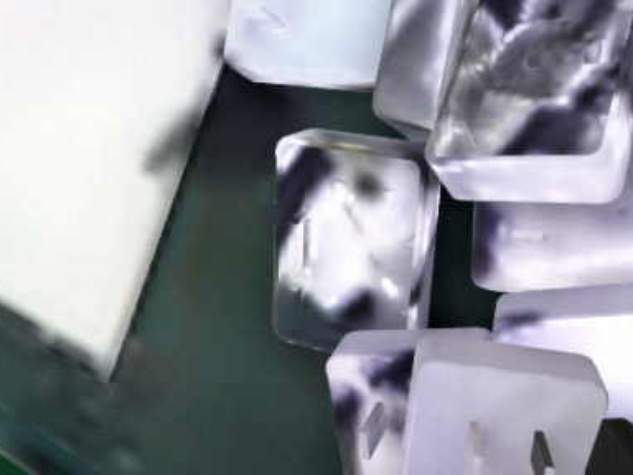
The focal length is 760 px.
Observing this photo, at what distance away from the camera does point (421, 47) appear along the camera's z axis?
0.162 m

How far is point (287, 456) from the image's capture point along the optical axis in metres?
0.208

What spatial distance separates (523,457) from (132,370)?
126 mm

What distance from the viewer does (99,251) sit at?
0.233 metres

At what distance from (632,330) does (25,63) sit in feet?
0.662

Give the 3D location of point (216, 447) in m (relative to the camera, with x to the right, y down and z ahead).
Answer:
(-0.028, 0.060, 0.216)

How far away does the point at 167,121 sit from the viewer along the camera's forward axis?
22.7 cm

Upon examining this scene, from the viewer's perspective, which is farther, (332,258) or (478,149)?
(332,258)

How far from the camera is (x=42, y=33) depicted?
24.8 centimetres

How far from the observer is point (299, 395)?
0.682ft

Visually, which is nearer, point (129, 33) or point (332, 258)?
point (332, 258)

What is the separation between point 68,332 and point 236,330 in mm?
57

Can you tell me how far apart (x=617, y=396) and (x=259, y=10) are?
0.402 feet

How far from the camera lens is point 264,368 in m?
0.212

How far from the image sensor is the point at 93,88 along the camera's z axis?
239mm

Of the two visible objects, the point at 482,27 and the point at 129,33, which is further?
the point at 129,33

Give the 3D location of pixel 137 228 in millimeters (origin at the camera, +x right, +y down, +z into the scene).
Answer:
(-54, -3, 229)

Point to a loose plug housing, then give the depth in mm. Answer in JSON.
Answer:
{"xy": [526, 101], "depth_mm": 168}
